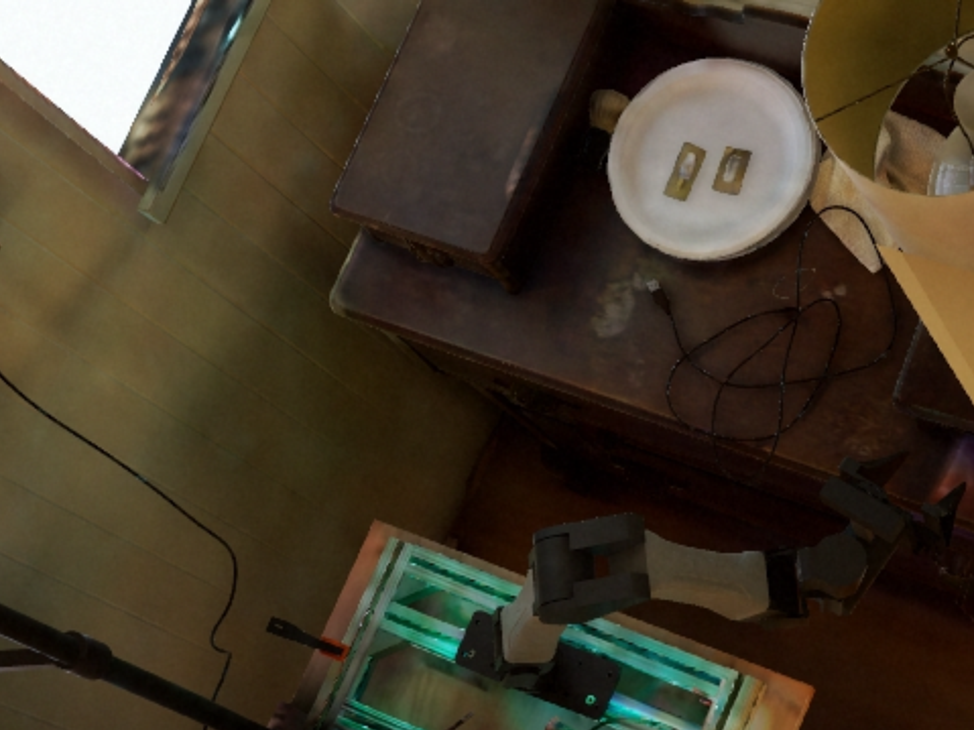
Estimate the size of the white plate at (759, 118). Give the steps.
True span ≈ 25.5 cm
Edges: (608, 158), (811, 158)
Span in pixels = 811 − 608 = 203 px
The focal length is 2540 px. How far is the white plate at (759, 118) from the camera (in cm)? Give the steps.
Depth = focal length × true span ÷ span in pixels = 2540 × 25.5 ÷ 203 = 319.1 cm
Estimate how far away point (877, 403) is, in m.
2.959
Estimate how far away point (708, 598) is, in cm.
267.0
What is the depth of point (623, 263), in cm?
311.6
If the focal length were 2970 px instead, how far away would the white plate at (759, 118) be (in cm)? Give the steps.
Depth = focal length × true span ÷ span in pixels = 2970 × 25.5 ÷ 203 = 373.1 cm
